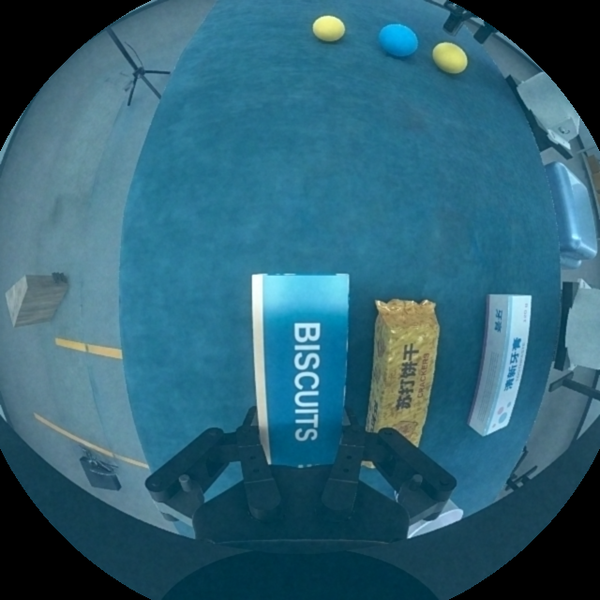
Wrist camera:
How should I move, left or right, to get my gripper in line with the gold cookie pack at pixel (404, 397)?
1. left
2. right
2. right
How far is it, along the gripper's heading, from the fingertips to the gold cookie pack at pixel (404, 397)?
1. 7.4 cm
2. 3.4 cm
2. 3.4 cm
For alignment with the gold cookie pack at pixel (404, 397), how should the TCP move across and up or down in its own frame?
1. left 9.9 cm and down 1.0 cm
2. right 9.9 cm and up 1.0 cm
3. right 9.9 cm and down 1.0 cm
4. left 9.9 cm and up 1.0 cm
3. right 9.9 cm and down 1.0 cm
